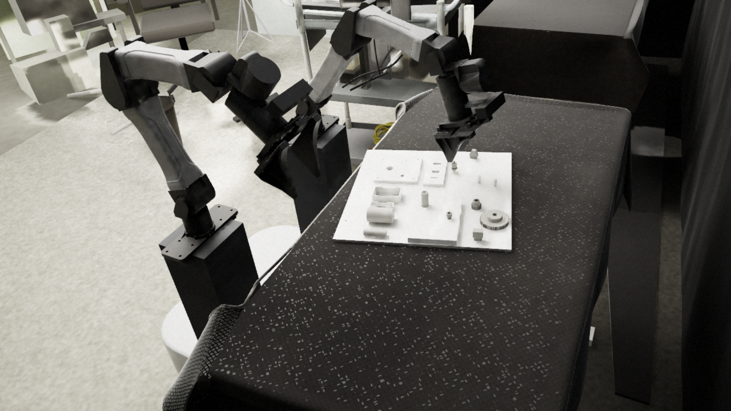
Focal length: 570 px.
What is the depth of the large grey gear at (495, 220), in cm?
119.7
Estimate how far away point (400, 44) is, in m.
1.279
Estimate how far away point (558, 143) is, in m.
1.490
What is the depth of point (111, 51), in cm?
105.1
